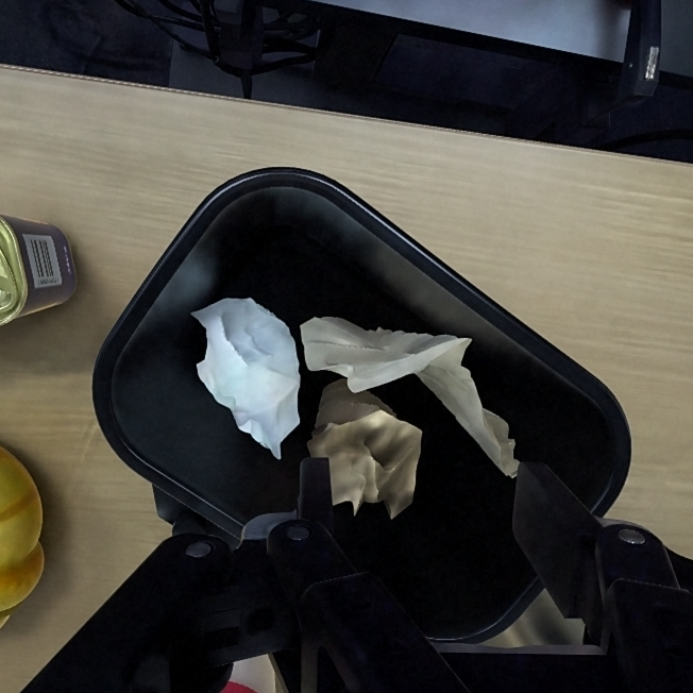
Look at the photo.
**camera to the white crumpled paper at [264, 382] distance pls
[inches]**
About 9.9 inches from the camera.

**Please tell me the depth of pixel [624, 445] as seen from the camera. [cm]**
Maybe 23.4 centimeters.

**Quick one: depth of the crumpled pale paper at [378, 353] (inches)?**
9.7 inches, roughly.

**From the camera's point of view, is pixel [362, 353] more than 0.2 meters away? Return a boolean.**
true

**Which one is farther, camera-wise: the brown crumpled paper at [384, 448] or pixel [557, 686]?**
I'd go with the brown crumpled paper at [384, 448].

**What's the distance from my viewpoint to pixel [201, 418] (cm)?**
The camera is 28.6 centimeters from pixel [201, 418].

